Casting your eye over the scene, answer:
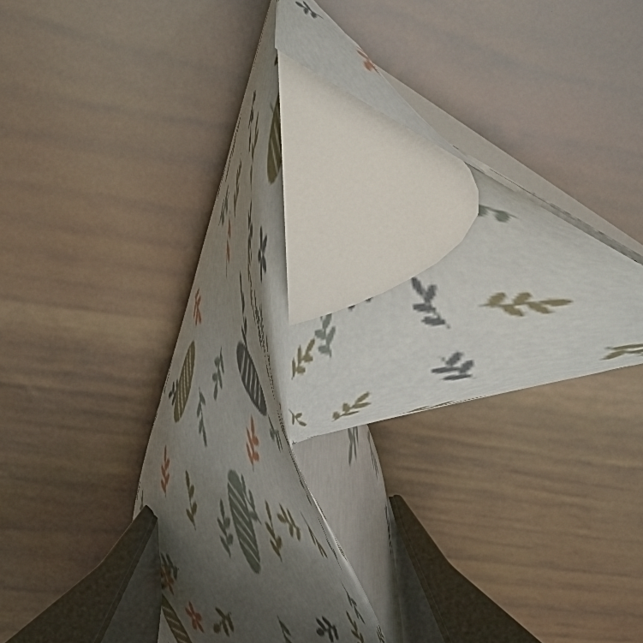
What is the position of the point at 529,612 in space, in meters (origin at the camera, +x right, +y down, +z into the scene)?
(0.052, 0.072, 0.196)

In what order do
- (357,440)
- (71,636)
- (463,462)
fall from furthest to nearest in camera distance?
(463,462) → (357,440) → (71,636)

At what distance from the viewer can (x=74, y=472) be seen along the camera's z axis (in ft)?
0.558

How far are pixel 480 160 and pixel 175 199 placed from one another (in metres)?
0.073

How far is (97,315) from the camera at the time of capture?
0.493ft

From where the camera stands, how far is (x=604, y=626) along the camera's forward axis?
19.9 centimetres

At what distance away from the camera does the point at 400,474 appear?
0.173 meters

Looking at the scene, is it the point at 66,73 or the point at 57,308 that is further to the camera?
the point at 57,308

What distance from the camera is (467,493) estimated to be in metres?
0.176

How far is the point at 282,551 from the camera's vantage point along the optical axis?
126 millimetres

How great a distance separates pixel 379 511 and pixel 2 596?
10.4 cm

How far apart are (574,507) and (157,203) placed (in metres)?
0.116

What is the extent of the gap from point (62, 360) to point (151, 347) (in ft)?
0.062

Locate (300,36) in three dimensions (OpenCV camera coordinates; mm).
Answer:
(-2, -30, 79)

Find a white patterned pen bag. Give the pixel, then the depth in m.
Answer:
[443,235], 0.085 m

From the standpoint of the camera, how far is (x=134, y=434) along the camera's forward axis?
165 millimetres

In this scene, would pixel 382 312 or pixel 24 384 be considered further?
pixel 24 384

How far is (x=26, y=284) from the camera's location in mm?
146
